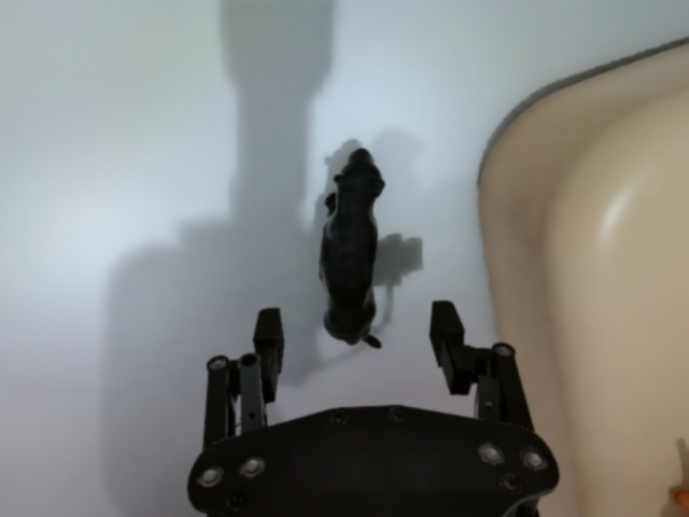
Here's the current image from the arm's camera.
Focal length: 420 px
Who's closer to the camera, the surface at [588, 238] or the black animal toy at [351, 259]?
surface at [588, 238]
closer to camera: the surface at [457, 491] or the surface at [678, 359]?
surface at [457, 491]
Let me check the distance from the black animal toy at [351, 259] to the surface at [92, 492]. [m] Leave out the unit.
0.260
